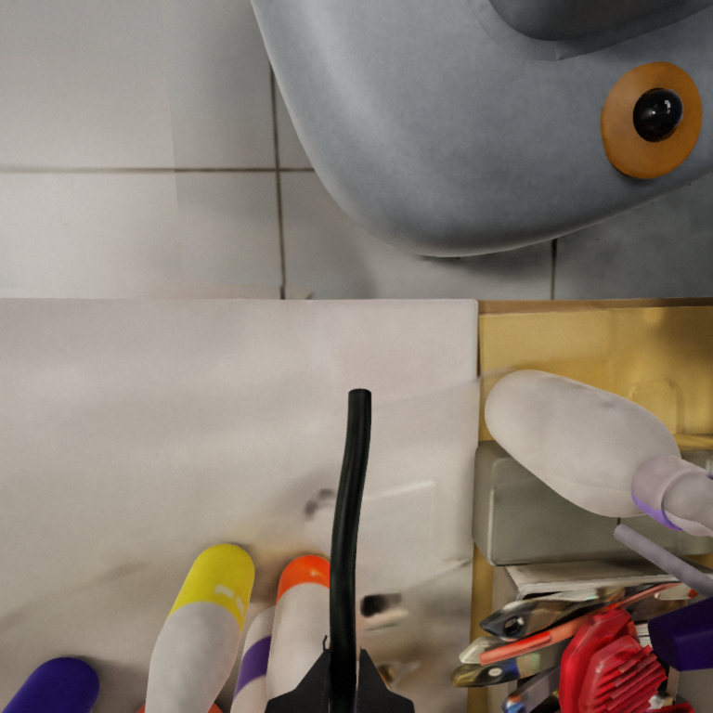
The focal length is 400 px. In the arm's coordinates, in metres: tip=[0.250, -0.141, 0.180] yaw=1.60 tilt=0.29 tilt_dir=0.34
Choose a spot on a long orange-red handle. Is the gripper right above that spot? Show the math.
Long orange-red handle: at (564, 628)
Spot straight below the gripper: (329, 436)
Gap right in the picture ≈ 0.167 m
Gap up in the picture ≈ -0.126 m
Picture right, in the arm's axes = (cos(yaw), sin(yaw)) = (cos(1.60), sin(1.60)) = (-0.029, 1.000)
Picture up, in the arm's axes = (-sin(yaw), cos(yaw)) = (-1.000, -0.029)
Move = gap right × picture right + gap up × picture up = 0.167 × (-0.029, 1.000) + (-0.126) × (-1.000, -0.029) = (0.121, 0.171) m
Target = tip + move = (0.250, -0.141) + (0.121, 0.171) = (0.371, 0.030) m
Distance to move = √(0.121² + 0.171²) = 0.209 m
Lined up (within 0.02 m)? 0.209 ≥ 0.02, so no
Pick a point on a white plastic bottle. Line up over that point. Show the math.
White plastic bottle: at (594, 448)
Spot straight below the gripper: (329, 436)
Gap right in the picture ≈ 0.139 m
Gap up in the picture ≈ 0.030 m (measured in the arm's xy plane; from this camera angle, the point appears below the landing spot)
Picture right, in the arm's axes = (cos(yaw), sin(yaw)) = (cos(1.60), sin(1.60)) = (-0.029, 1.000)
Picture up, in the arm's axes = (-sin(yaw), cos(yaw)) = (-1.000, -0.029)
Move = gap right × picture right + gap up × picture up = 0.139 × (-0.029, 1.000) + 0.030 × (-1.000, -0.029) = (-0.034, 0.138) m
Target = tip + move = (0.250, -0.141) + (-0.034, 0.138) = (0.216, -0.003) m
Distance to move = √((-0.034)² + 0.138²) = 0.142 m
Lined up already (within 0.02 m)? 0.142 ≥ 0.02, so no
